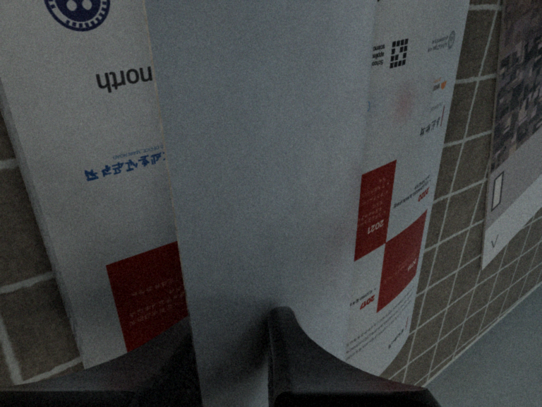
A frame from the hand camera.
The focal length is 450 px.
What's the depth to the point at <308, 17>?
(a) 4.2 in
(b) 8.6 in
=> a
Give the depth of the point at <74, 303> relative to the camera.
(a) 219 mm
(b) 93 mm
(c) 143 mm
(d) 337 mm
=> c
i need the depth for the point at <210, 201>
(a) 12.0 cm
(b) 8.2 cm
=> b
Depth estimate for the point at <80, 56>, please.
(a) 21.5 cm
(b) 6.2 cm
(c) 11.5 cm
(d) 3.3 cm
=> c
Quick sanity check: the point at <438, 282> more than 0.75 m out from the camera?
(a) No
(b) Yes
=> a
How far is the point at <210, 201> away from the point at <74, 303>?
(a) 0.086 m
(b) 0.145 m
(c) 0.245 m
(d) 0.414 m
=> a
